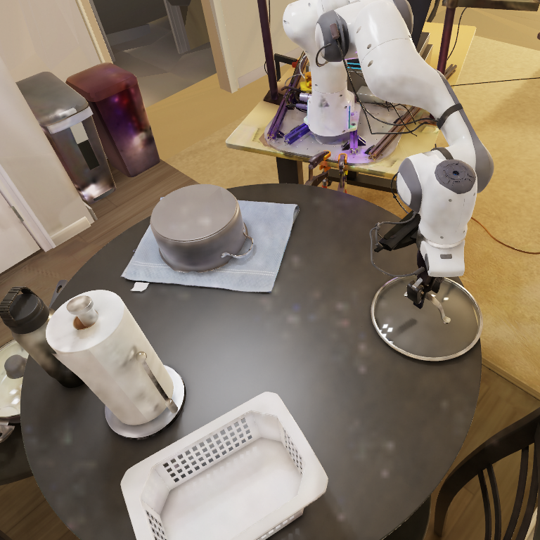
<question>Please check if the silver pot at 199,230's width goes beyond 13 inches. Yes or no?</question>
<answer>no</answer>
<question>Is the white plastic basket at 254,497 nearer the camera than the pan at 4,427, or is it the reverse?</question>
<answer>the white plastic basket</answer>
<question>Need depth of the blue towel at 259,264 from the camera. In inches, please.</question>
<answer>47.2 inches</answer>
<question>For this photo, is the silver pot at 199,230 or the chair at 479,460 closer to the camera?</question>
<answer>the chair</answer>
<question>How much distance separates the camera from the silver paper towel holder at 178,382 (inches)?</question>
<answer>38.4 inches</answer>
